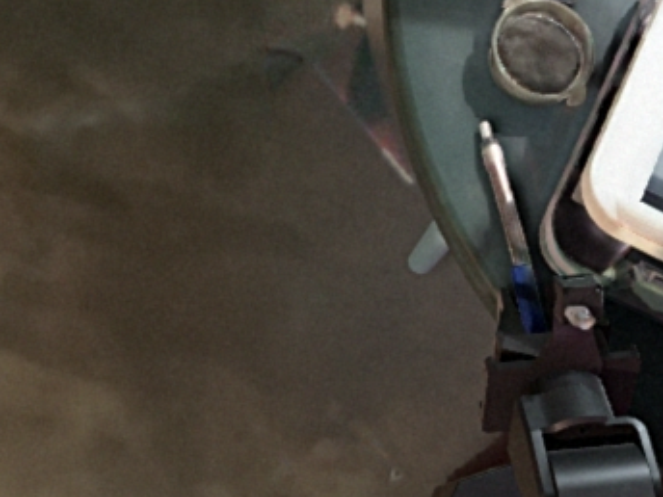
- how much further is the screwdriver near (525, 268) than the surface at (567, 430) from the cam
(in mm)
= 131
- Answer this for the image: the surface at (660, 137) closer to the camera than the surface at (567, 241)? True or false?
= True.
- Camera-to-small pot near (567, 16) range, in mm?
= 888
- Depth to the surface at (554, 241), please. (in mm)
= 828
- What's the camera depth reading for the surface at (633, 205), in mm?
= 715
